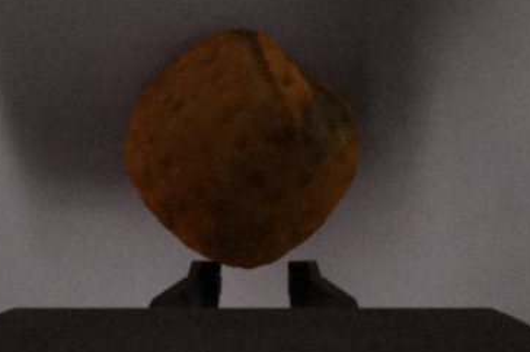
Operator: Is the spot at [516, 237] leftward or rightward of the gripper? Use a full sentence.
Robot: To line up with the spot at [516, 237], the gripper must shift right.
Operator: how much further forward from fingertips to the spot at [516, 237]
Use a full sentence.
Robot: The approach depth from the fingertips to the spot at [516, 237] is about 4.7 centimetres.
